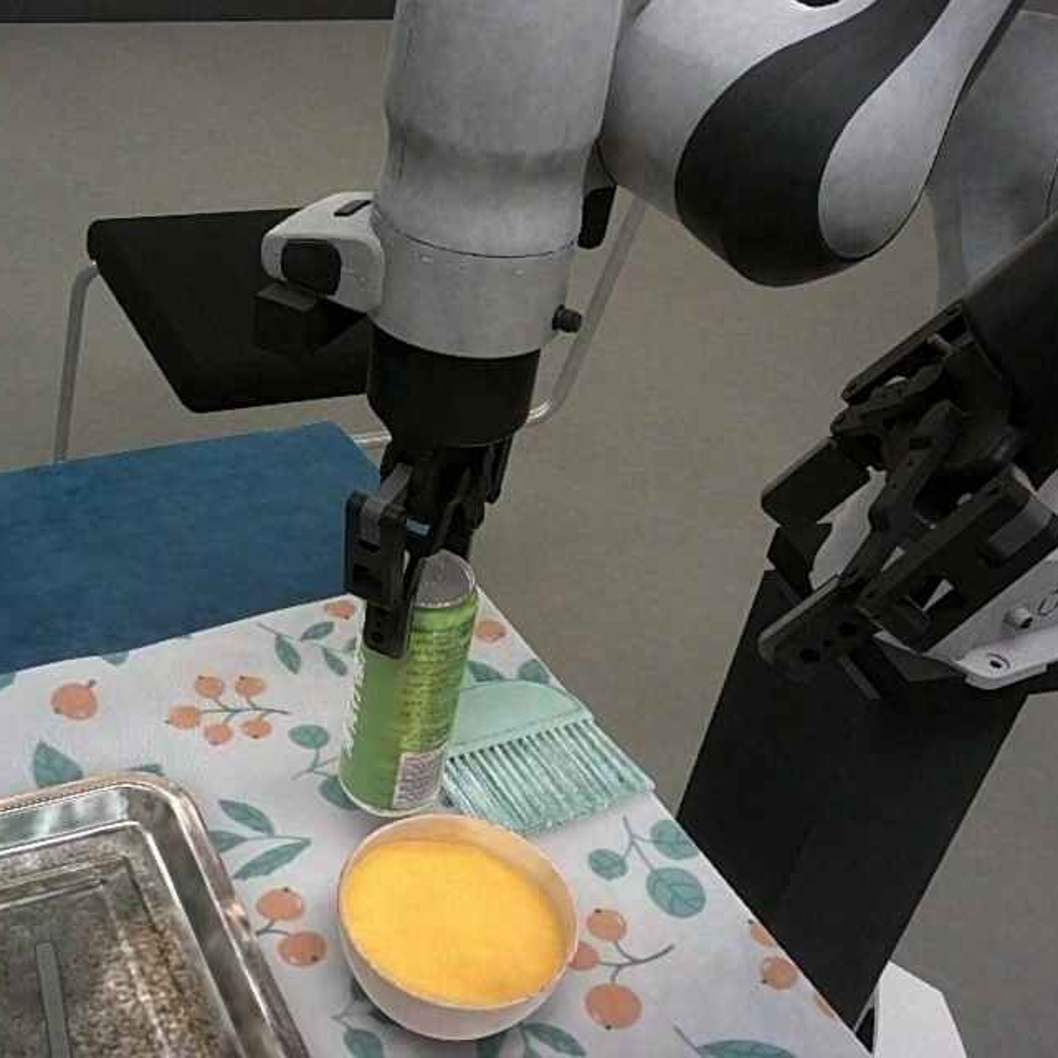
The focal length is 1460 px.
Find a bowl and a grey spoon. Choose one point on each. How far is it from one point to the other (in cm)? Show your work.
Bowl: pixel (467, 918), depth: about 72.0 cm
Grey spoon: pixel (53, 997), depth: about 68.3 cm
Gap in the image plane: about 19.7 cm
Depth gap = 72.0 - 68.3 = 3.7 cm
Total distance = sqrt(gap in the image plane^2 + depth gap^2) = sqrt(19.7^2 + 3.7^2) = 20.0 cm
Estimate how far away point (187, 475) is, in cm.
106.1
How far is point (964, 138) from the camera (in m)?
0.84
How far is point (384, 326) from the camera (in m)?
0.61
